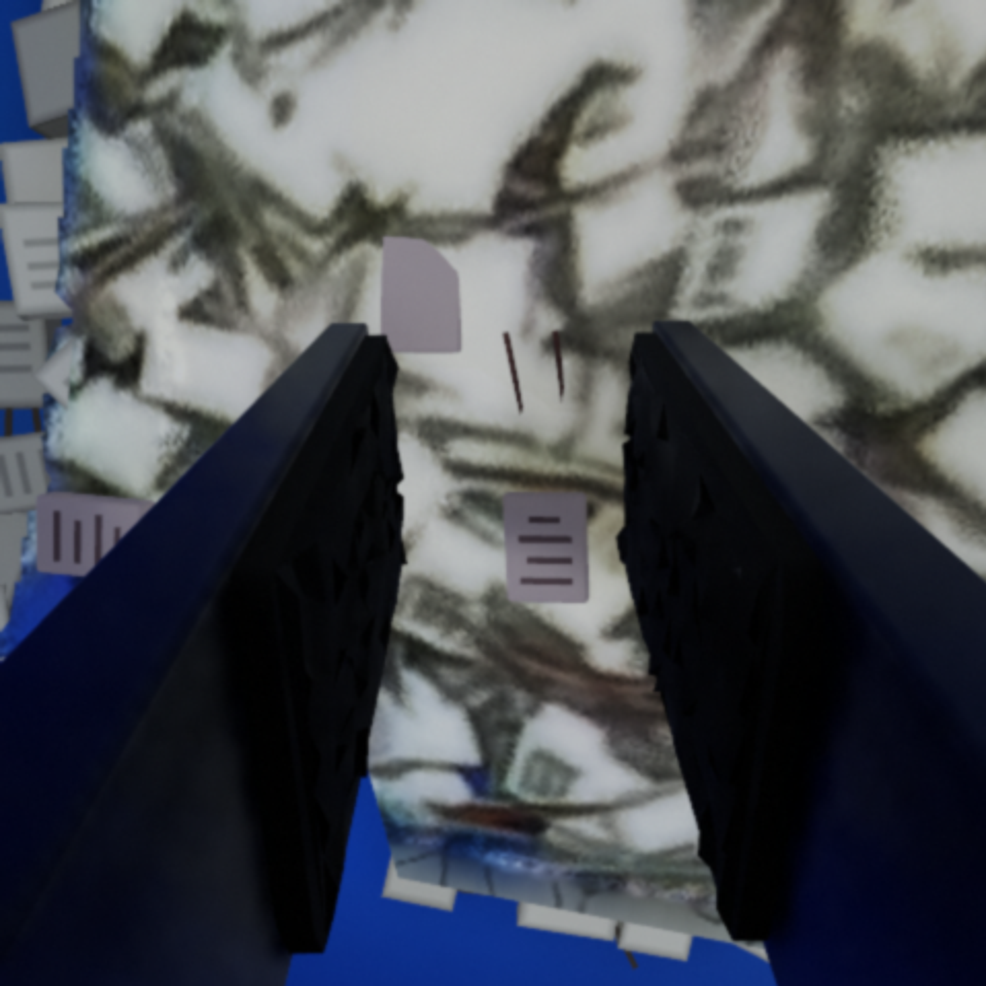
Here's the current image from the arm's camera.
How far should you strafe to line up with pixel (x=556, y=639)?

Right by 0.2 inches

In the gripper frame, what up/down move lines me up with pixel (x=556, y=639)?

Down by 1.2 inches

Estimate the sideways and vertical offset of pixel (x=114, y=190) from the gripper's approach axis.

Left by 2.0 inches and up by 0.9 inches

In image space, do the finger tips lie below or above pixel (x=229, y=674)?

Above

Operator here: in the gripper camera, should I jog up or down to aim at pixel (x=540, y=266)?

Up

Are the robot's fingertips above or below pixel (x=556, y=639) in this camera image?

Above

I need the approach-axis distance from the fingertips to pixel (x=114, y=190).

About 1.5 inches

